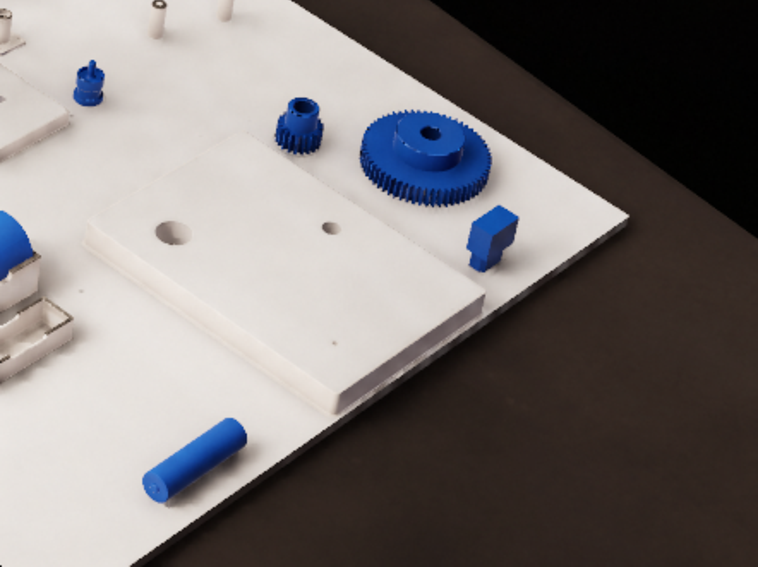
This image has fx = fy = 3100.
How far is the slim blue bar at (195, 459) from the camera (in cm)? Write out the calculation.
Physical span ≈ 5.1 cm
Edges: (147, 493), (243, 426)
Span in the image = √((243 − 147)² + (493 − 426)²) = 117 px
Distance = focal length × physical span ÷ span in the image = 3100 × 5.1 ÷ 117 = 135.1 cm
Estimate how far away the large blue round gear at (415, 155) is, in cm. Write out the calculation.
Physical span ≈ 6.2 cm
Edges: (361, 142), (488, 174)
Span in the image = √((488 − 361)² + (174 − 142)²) = 131 px
Distance = focal length × physical span ÷ span in the image = 3100 × 6.2 ÷ 131 = 146.7 cm
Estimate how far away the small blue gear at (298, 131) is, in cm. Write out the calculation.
Physical span ≈ 2.7 cm
Edges: (294, 153), (306, 97)
Span in the image = √((306 − 294)² + (153 − 97)²) = 57 px
Distance = focal length × physical span ÷ span in the image = 3100 × 2.7 ÷ 57 = 146.8 cm
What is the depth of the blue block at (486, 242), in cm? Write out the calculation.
Physical span ≈ 3.2 cm
Edges: (471, 267), (507, 209)
Span in the image = √((507 − 471)² + (267 − 209)²) = 68 px
Distance = focal length × physical span ÷ span in the image = 3100 × 3.2 ÷ 68 = 145.9 cm
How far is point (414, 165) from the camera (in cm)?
147.4
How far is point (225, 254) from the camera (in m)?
1.391
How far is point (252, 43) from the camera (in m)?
1.542
